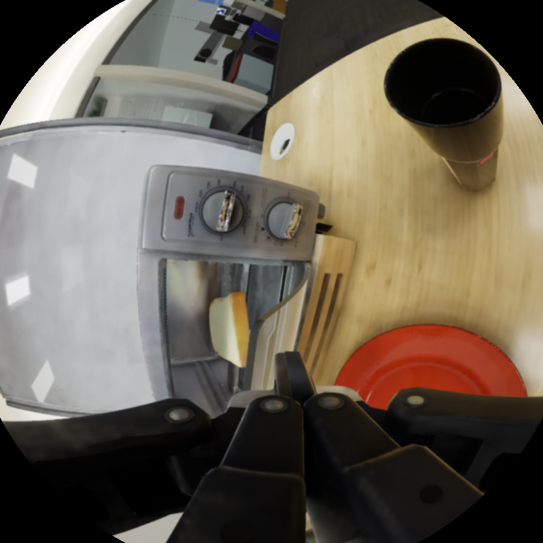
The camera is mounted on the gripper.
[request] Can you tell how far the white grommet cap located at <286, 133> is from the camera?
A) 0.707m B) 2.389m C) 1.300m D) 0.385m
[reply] D
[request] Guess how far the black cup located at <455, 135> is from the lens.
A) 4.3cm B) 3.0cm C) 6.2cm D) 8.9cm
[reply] C
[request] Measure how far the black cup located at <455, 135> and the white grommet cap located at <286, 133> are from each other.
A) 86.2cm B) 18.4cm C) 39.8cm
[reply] C
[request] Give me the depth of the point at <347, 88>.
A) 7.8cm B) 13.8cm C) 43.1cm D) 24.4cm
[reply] D
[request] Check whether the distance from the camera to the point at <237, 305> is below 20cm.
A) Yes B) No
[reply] B
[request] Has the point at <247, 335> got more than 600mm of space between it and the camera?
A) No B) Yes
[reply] A
